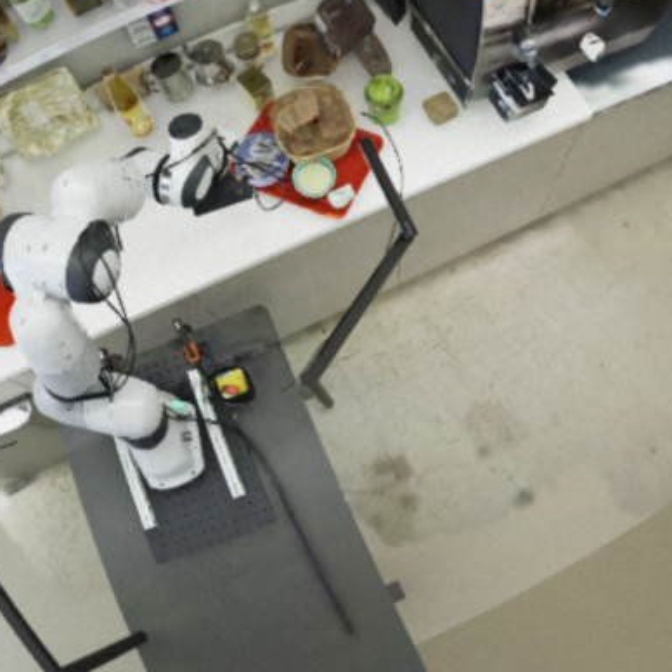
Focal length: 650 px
### camera to the espresso machine at (553,12) distance pls
A rough figure will do.
125 cm.

### Is the surface at (501,510) located more distant from the camera compared to the woven basket at (309,151)?
Yes.

### How do the surface at (451,593) and the surface at (220,82) compare, which is closer to the camera?
The surface at (220,82).

### Estimate how far from the lens the surface at (402,390) is. A rough figure will do.
241 cm.

### Is it the surface at (475,513) or the surface at (281,447) that's farther from the camera?
The surface at (475,513).

### Depth of the surface at (456,593) from the viewer? A rough figure will do.
222 cm.

### How far away does the foil bag at (35,115) sit from the point where this was shot? A rough figure will do.
162 cm.

